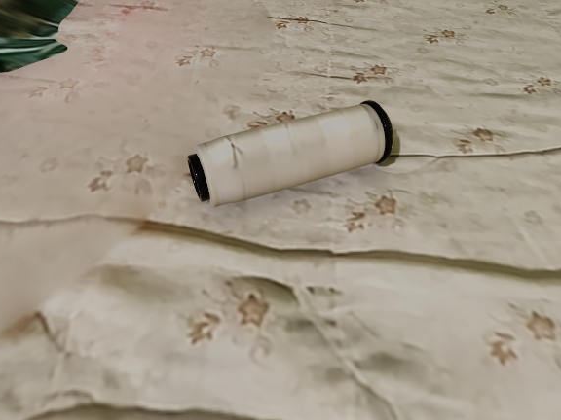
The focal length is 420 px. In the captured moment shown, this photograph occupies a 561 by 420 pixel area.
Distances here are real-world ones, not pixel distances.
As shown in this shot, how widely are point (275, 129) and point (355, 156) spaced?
5.1cm

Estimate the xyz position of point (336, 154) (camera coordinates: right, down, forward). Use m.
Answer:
(0.033, -0.033, 0.243)

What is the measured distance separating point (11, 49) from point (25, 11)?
5.8 centimetres

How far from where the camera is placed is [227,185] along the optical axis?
22.9 centimetres

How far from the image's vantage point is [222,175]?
226mm

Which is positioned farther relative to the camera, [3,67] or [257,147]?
[3,67]

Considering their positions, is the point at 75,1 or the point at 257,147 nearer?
the point at 257,147

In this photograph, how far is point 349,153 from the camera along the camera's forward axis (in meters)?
0.246

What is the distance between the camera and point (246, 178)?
23.0 cm

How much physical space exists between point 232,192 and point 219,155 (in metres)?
0.022

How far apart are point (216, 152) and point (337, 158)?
7.0 centimetres

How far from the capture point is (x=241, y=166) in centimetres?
22.8

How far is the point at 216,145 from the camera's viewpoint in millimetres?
231

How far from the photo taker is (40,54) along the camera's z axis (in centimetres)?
35.9

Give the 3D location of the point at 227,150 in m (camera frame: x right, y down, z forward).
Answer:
(-0.029, -0.033, 0.229)

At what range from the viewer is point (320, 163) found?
24.3 centimetres

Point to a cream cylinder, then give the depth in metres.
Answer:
[243, 173], 0.229 metres

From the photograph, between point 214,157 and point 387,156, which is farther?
point 387,156
